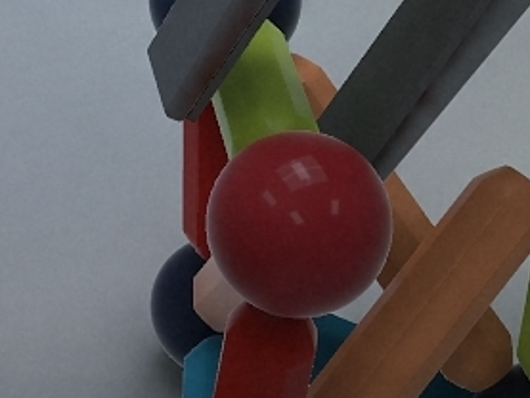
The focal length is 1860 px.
the red ball at (291, 203) measured width (cm) = 3.3
